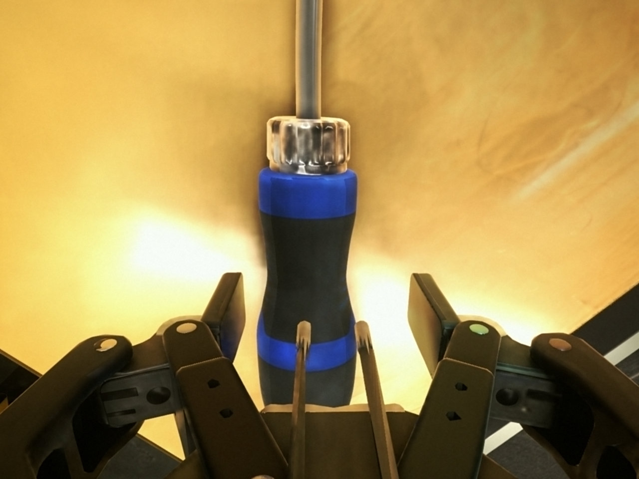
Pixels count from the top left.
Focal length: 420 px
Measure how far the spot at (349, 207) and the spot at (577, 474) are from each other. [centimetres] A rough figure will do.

Somewhere around 9 centimetres.

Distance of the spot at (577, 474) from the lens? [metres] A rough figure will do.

0.10 metres.

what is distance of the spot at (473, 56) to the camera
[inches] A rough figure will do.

Somewhere near 6 inches.

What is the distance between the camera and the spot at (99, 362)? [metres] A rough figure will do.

Looks like 0.10 metres.

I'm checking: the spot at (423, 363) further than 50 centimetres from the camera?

no

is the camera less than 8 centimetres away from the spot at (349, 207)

no

